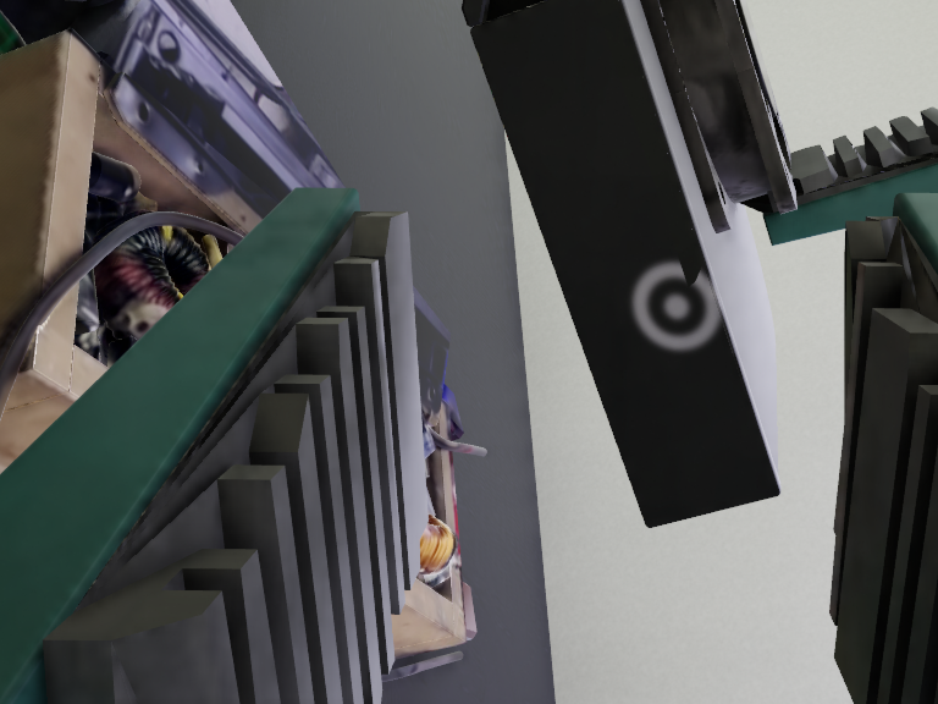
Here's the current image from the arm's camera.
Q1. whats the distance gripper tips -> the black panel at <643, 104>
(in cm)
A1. 4.7 cm from the fingertips.

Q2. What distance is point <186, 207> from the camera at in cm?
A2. Roughly 39.6 cm.

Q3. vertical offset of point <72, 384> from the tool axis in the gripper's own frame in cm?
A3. 10.0 cm down in the wrist view.

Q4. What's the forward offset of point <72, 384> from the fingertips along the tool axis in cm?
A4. Point <72, 384>: 19.1 cm.

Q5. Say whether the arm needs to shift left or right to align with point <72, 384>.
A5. Left, judging by the image.

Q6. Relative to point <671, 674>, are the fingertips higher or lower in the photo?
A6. In the photo, the fingertips appear higher than point <671, 674>.

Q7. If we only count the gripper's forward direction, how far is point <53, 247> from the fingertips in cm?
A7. Looks like 21.3 cm.

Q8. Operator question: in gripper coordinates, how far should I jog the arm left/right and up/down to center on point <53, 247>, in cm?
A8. Shift 14.6 cm left and 7.2 cm down.

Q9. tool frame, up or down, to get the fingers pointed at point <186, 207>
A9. Shift down.

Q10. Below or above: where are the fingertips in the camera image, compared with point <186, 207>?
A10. In the camera image, the fingertips are below point <186, 207>.

